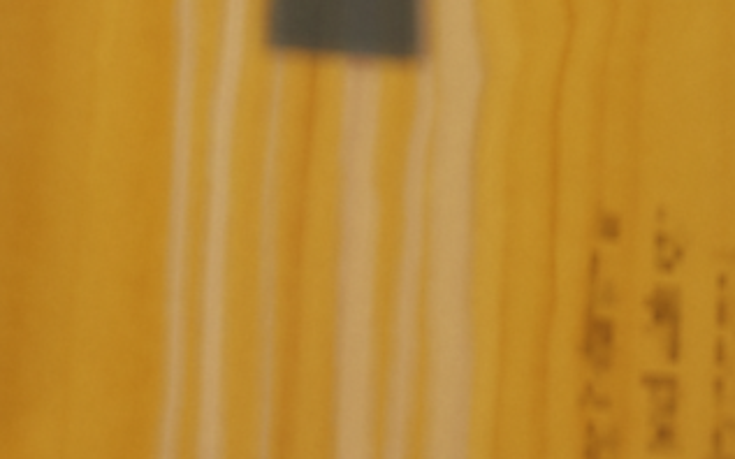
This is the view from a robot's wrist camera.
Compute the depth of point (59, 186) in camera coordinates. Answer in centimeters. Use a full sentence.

Point (59, 186) sits 6.1 cm from the camera.

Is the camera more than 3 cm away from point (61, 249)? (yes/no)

yes

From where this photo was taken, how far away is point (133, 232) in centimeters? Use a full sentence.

The range from the camera to point (133, 232) is 6.2 cm.

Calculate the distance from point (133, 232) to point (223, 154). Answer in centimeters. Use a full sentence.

The distance separating point (133, 232) and point (223, 154) is roughly 0.6 cm.

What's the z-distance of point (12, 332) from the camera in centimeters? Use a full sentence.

The distance between the camera and point (12, 332) comes out to 6.1 cm.

